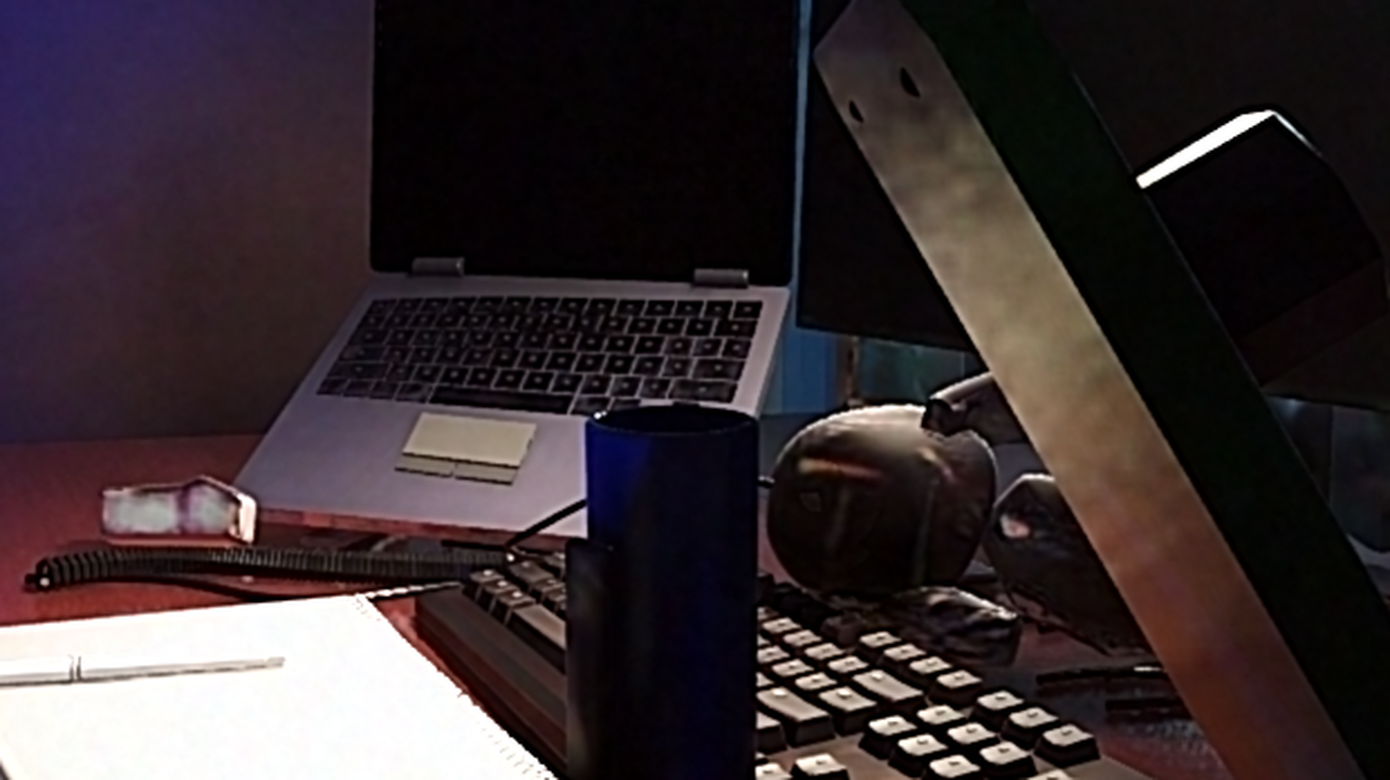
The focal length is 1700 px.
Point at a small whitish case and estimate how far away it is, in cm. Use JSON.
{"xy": [202, 516], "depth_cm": 94.8}
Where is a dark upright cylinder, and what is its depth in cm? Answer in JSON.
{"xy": [673, 691], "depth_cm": 9.6}
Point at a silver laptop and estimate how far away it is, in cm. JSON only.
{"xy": [566, 193], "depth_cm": 113.5}
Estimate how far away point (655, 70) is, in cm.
111.0
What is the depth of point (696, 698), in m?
0.096
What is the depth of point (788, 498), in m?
0.735
